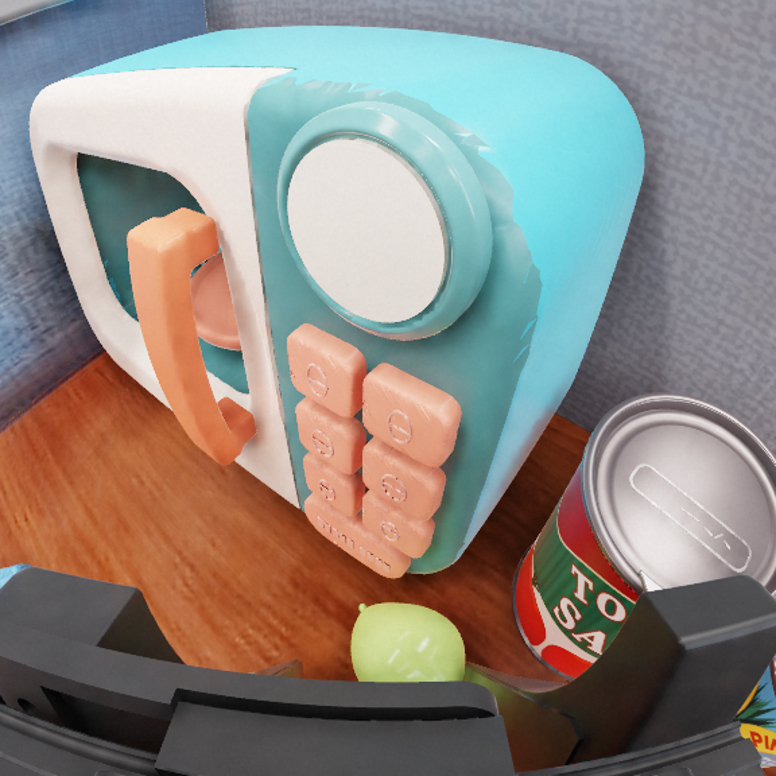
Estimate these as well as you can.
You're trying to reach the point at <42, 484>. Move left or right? left
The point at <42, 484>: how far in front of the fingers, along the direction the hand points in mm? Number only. 63
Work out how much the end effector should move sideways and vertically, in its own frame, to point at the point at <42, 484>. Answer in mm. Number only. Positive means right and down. [-165, -30]
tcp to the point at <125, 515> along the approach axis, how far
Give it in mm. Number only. 53
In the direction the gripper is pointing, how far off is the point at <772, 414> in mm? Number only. 26
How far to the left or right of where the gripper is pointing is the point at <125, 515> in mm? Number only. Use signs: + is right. -110
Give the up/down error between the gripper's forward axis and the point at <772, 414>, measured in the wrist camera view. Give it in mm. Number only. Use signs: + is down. -80
